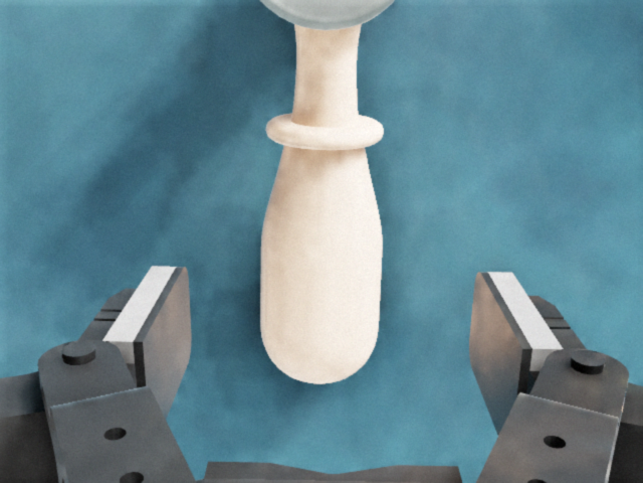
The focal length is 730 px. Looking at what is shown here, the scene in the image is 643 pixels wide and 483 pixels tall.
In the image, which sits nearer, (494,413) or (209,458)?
(494,413)

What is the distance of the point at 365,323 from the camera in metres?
0.17

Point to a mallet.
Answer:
[326, 346]

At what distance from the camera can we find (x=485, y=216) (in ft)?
0.65

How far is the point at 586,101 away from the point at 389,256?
67 millimetres

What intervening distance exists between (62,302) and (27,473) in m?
0.10

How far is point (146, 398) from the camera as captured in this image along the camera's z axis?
3.58 inches

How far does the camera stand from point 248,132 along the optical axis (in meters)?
0.20

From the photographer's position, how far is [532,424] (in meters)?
0.09

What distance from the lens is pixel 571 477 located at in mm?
78

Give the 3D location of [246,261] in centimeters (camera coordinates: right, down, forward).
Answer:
(-2.0, 0.5, 19.9)

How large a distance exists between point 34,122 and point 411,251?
0.11m

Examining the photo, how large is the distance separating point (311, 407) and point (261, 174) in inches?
2.58

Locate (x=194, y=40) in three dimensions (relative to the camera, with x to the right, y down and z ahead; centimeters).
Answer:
(-3.4, -5.3, 19.5)

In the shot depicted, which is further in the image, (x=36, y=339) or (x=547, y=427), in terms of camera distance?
(x=36, y=339)

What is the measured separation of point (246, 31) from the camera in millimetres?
194

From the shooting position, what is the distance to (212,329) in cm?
20.1

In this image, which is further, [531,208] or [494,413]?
[531,208]
